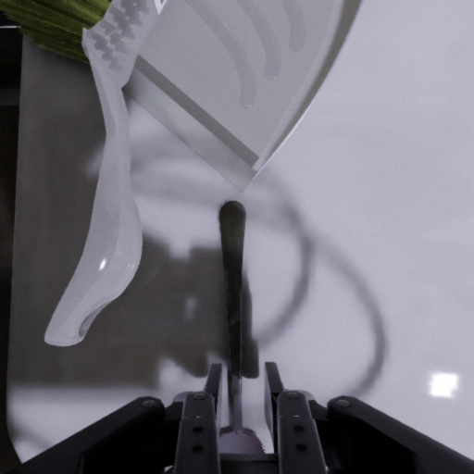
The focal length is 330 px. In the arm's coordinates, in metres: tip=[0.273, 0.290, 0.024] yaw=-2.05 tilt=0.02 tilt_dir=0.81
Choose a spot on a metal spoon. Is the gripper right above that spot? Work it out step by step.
Metal spoon: at (242, 444)
Going straight down, the gripper lands at: (243, 371)
Gap right in the picture ≈ 0.000 m
Gap up in the picture ≈ -0.043 m
Picture right, in the arm's axes = (cos(yaw), sin(yaw)) = (cos(-2.05), sin(-2.05)) = (-0.461, -0.887)
Picture up, in the arm's axes = (-sin(yaw), cos(yaw)) = (0.887, -0.461)
Move = gap right × picture right + gap up × picture up = 0.000 × (-0.461, -0.887) + (-0.043) × (0.887, -0.461) = (-0.038, 0.020) m
Goal = tip + move = (0.273, 0.290) + (-0.038, 0.020) = (0.235, 0.310) m
Distance to move = √((-0.038)² + 0.020²) = 0.043 m
Lined up (within 0.02 m)? 0.043 ≥ 0.02, so no
